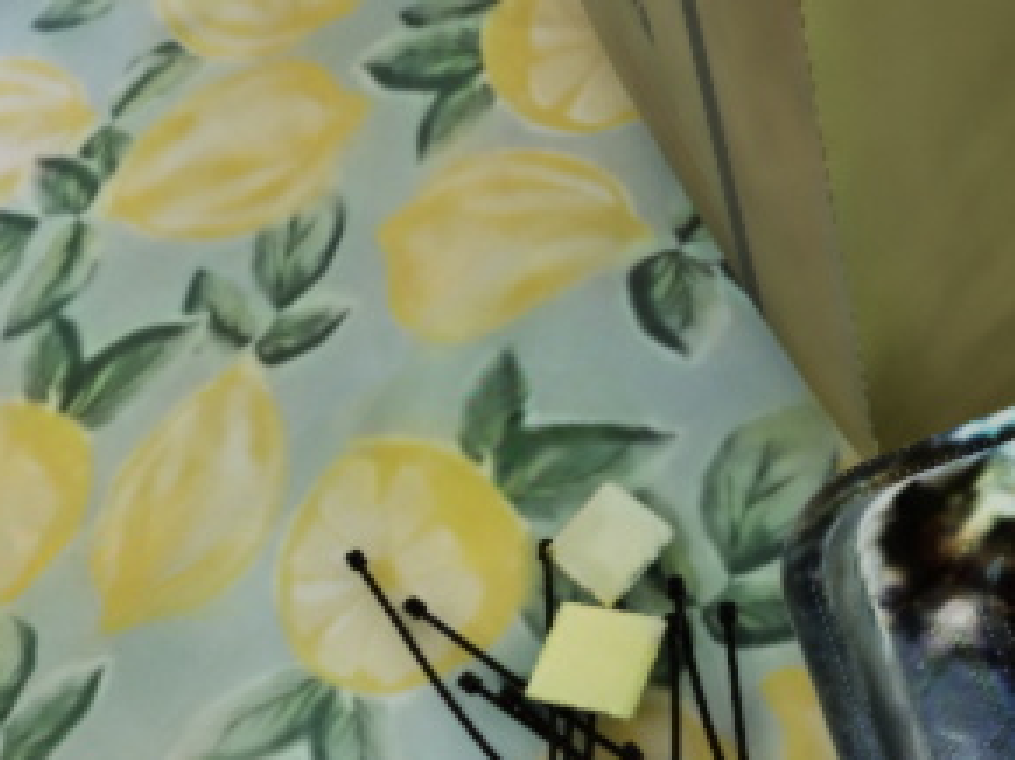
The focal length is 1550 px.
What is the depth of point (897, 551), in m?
0.297
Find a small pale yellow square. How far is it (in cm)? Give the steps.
Location: (582, 677)
Edges: (586, 710), (606, 610)
Span in the image = √((606 − 586)² + (710 − 610)²) = 102 px
Real span ≈ 2.5 cm
Distance = focal length × real span ÷ span in the image = 1550 × 2.5 ÷ 102 = 38.0 cm
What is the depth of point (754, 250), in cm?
37.3
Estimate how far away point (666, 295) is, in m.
0.412
